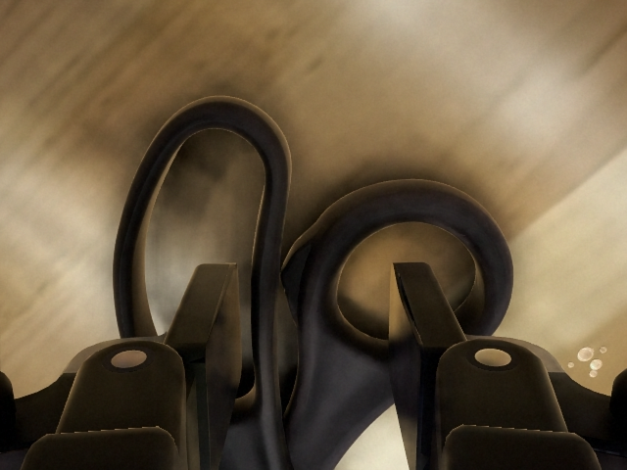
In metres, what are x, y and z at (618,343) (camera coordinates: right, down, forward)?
(0.062, 0.022, 0.145)

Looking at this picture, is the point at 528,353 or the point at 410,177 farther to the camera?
the point at 410,177

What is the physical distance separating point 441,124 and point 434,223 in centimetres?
1.9

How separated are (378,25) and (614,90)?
4.5 cm

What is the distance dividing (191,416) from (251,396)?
4.7 centimetres

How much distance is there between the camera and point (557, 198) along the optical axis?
0.136 metres

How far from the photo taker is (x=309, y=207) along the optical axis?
13.7cm

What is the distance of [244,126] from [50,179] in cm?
4.5

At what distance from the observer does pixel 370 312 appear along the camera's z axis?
143 millimetres

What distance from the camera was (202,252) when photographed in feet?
0.458

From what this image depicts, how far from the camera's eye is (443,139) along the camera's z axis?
133mm

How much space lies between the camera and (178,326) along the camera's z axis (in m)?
0.097

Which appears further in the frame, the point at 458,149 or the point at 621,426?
the point at 458,149

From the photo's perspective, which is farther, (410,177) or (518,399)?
(410,177)

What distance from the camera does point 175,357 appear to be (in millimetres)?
83

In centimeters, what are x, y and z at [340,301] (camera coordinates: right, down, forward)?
(0.5, 1.3, 14.3)

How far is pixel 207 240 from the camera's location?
13.9cm

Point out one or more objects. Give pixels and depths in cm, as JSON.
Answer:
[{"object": "scissors", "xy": [334, 366], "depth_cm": 13.5}]
